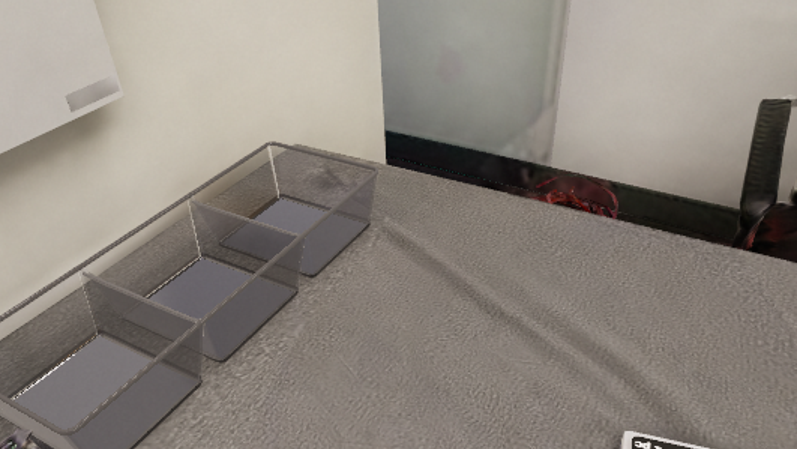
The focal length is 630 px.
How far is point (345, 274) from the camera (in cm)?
53.0
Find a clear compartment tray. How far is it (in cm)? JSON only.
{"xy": [248, 260], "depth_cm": 52.5}
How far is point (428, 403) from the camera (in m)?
0.420
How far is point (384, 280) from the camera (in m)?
0.523
